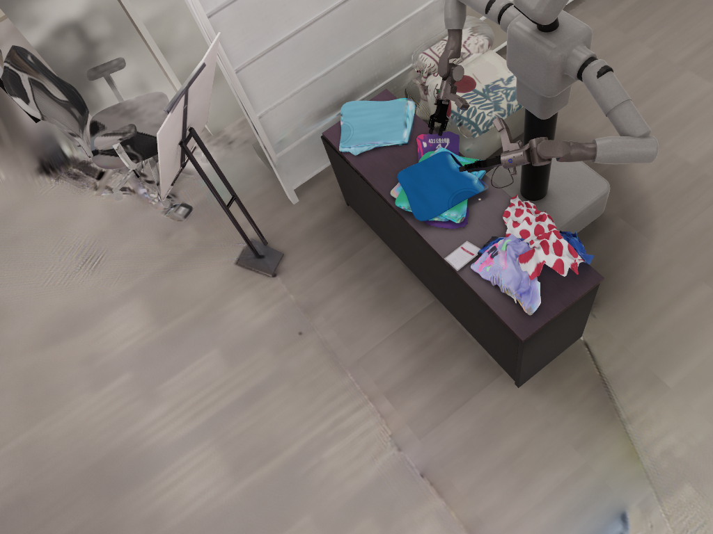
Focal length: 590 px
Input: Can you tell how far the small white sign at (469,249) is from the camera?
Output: 2.4 meters or so.
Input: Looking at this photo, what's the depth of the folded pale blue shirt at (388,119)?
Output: 2.8 meters or so.
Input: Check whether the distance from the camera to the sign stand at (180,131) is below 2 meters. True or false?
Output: False
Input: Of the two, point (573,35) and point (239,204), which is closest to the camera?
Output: Looks like point (573,35).
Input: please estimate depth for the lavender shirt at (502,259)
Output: The camera is 2.3 meters from the lavender shirt at (502,259).
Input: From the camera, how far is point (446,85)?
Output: Close to 2.5 meters.
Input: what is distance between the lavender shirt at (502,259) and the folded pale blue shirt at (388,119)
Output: The distance is about 0.9 meters.
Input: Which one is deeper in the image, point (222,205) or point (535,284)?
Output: Point (222,205) is the farther one.
